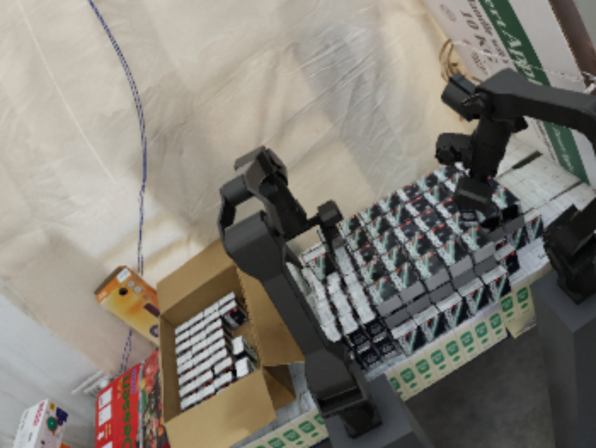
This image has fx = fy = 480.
camera range to the open brown carton @ <208, 285> (inches) ... 49.5
the spot at <138, 99> distance from lens (inches) ... 41.4
nearest to cam (the spot at <538, 443>|the spot at <418, 287>) ... spot at <418, 287>
direct distance the spot at <138, 99>–the open brown carton @ <208, 285> (inches) ... 20.3
Distance (the spot at <474, 361>, the spot at <402, 367>) (inches) ... 40.6
the spot at <373, 247> depth from viewpoint (inches) ... 40.7
range to the spot at <201, 305> (inches) ... 50.6
depth to the spot at <402, 367> (inches) ... 36.7
